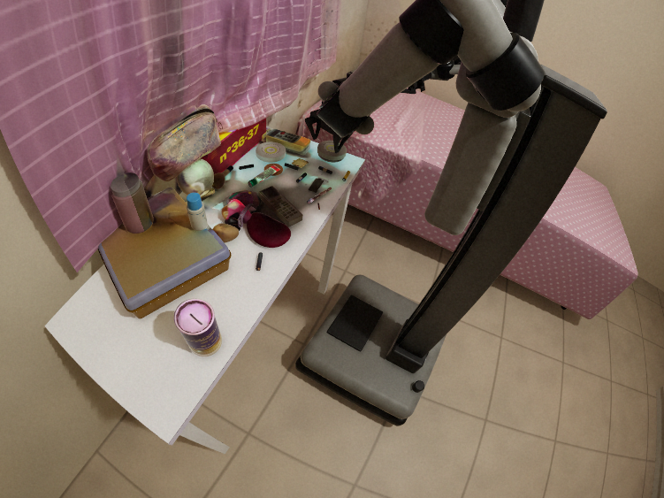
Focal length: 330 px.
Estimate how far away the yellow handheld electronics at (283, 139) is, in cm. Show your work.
Real size ≈ 15.0 cm
Opposite edges: (266, 134), (310, 148)
Size in the image = √((310 − 266)² + (148 − 134)²) = 46 px
Depth = focal length × real size / size in the image = 330 × 15.0 / 46 = 107.6 cm
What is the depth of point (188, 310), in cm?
51.1
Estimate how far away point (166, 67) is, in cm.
62.3
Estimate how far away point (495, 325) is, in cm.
139.0
